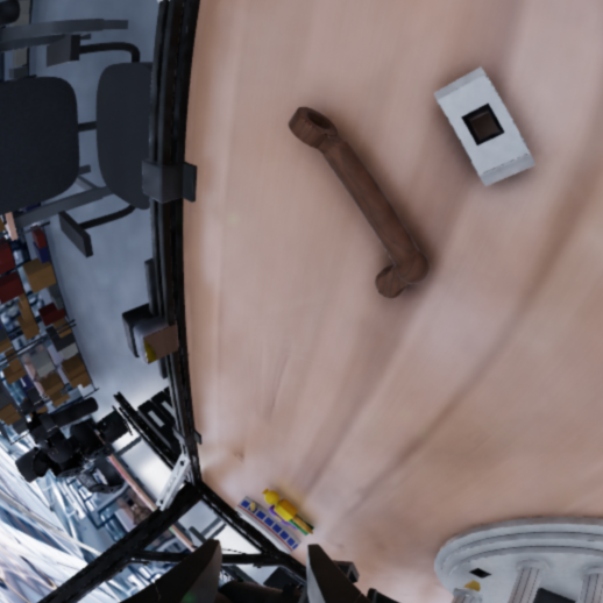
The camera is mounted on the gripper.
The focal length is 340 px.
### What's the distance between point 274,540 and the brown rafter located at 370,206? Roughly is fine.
around 48 cm

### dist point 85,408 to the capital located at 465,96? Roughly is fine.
around 70 cm

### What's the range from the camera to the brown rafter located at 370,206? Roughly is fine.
around 14 cm

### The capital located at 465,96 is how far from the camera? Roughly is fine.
around 9 cm

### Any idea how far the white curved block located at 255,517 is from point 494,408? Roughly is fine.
around 41 cm

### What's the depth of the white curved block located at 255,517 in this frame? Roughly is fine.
around 42 cm

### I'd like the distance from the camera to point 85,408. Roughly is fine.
around 53 cm

